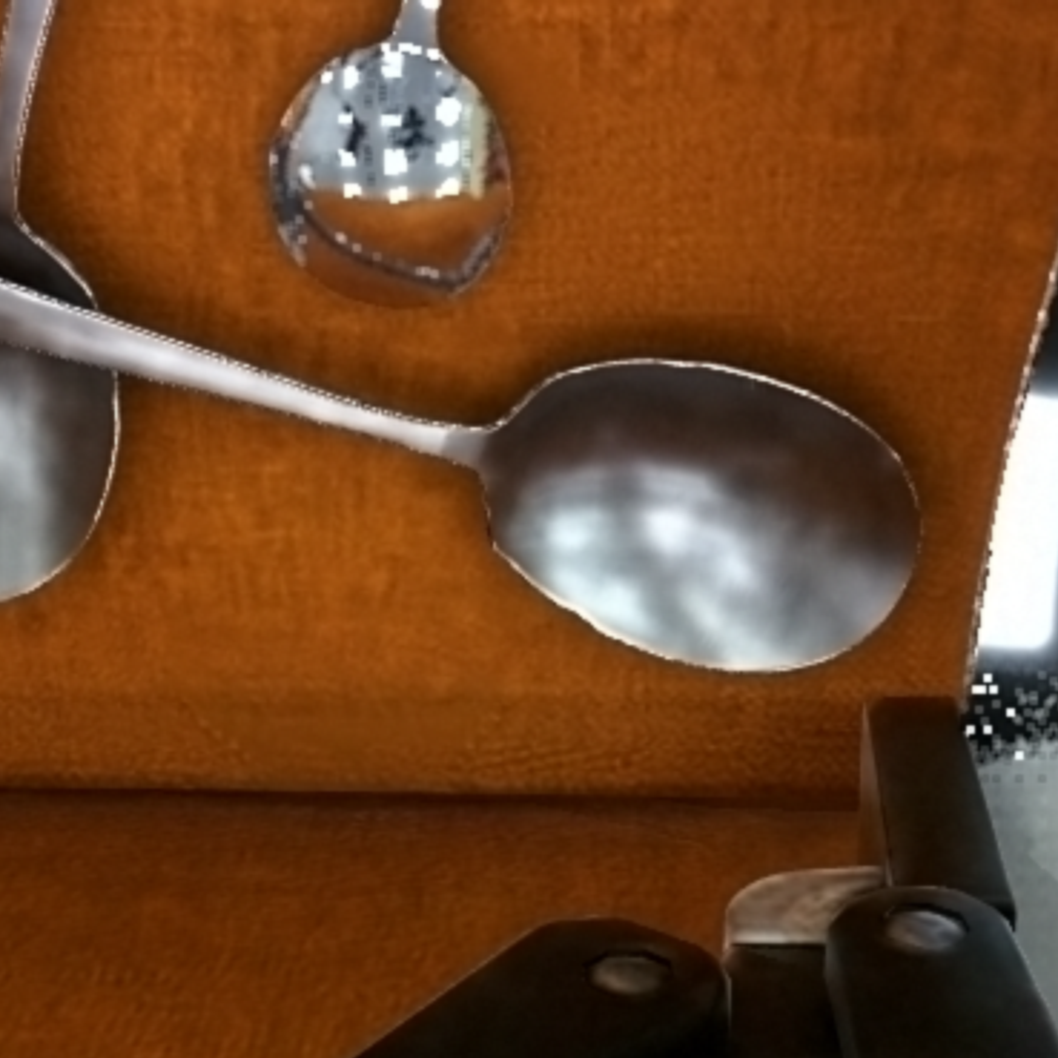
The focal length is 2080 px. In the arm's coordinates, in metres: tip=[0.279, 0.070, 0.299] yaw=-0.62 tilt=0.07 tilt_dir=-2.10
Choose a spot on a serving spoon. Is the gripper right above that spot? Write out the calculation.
Serving spoon: pixel (703, 494)
Where the gripper would land: (859, 213)
Error right in the image ≈ -0.026 m
Error up in the image ≈ -0.053 m
Image right, in the arm's axes = (cos(yaw), sin(yaw)) = (cos(-0.62), sin(-0.62)) = (0.814, -0.581)
Image up, in the arm's axes = (-sin(yaw), cos(yaw)) = (0.581, 0.814)
Move = error right * image right + error up * image up = -0.026 * (0.814, -0.581) + (-0.053) * (0.581, 0.814) = (-0.052, -0.028) m
Target = tip + move = (0.279, 0.070) + (-0.052, -0.028) = (0.227, 0.042) m
Length of the move = sqrt((-0.052)^2 + (-0.028)^2) = 0.059 m
Lined up (within 0.02 m)? 0.059 >= 0.02, so no
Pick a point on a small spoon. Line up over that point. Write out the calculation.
Small spoon: pixel (428, 222)
Where the gripper would land: (859, 213)
Error right in the image ≈ -0.074 m
Error up in the image ≈ 0.000 m
Image right, in the arm's axes = (cos(yaw), sin(yaw)) = (cos(-0.62), sin(-0.62)) = (0.814, -0.581)
Image up, in the arm's axes = (-sin(yaw), cos(yaw)) = (0.581, 0.814)
Move = error right * image right + error up * image up = -0.074 * (0.814, -0.581) + 0.000 * (0.581, 0.814) = (-0.060, 0.043) m
Target = tip + move = (0.279, 0.070) + (-0.060, 0.043) = (0.219, 0.113) m
Length of the move = sqrt((-0.060)^2 + 0.043^2) = 0.074 m
Lined up to begin with (within 0.02 m)? 0.074 >= 0.02, so no
